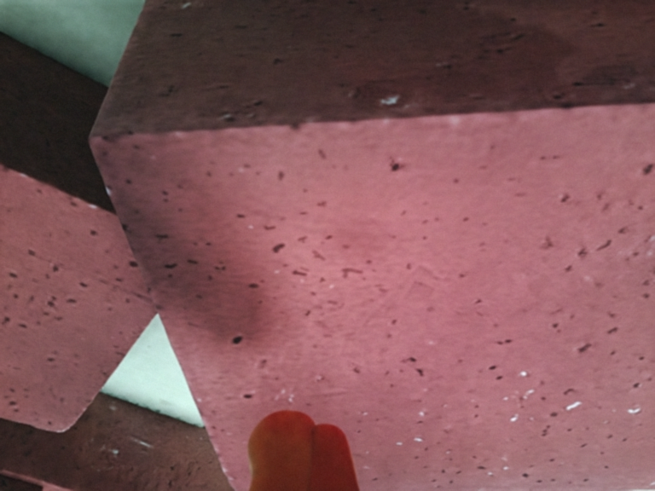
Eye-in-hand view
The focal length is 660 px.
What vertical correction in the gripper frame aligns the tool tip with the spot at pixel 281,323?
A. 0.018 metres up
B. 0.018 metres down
A. 0.018 metres up
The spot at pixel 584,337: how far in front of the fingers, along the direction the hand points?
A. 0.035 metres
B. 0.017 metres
B. 0.017 metres
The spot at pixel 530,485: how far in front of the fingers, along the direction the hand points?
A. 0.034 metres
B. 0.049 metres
A. 0.034 metres
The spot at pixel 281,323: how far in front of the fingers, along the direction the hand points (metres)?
0.016 metres
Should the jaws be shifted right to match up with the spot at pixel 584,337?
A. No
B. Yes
B. Yes
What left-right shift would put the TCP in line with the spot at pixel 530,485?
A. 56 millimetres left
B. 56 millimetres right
B. 56 millimetres right
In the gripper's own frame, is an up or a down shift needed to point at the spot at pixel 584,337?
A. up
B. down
A. up
